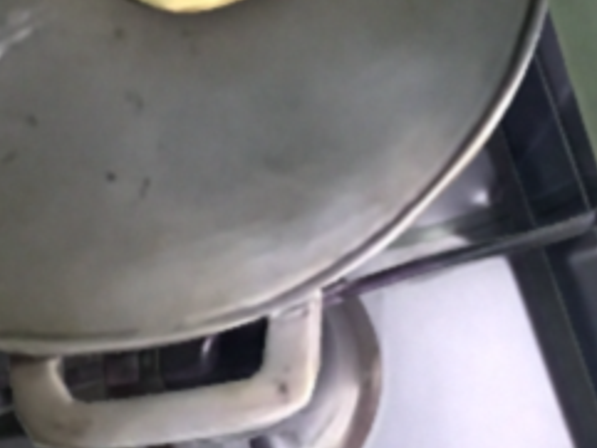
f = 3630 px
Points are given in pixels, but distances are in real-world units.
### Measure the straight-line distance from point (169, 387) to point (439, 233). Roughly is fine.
~0.1 m

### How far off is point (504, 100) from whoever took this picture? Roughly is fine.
~1.2 m

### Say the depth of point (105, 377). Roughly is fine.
~1.2 m

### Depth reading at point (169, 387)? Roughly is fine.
~1.2 m

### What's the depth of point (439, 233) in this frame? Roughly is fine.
~1.2 m

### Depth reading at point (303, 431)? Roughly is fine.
~1.2 m

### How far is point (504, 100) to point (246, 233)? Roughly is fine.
~0.1 m

